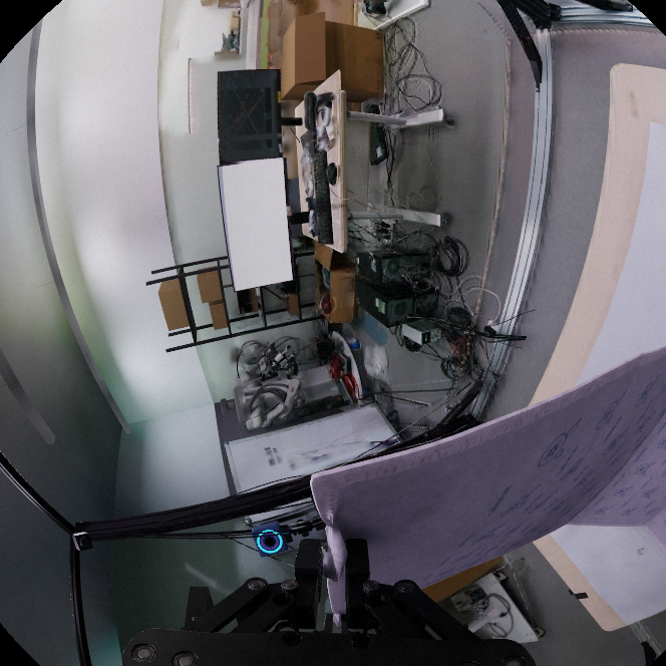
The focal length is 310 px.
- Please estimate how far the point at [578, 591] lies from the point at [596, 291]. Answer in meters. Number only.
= 0.705
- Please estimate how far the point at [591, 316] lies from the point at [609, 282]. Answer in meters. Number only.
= 0.070
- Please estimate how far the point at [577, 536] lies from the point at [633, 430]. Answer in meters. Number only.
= 0.482
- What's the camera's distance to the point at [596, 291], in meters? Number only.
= 0.369
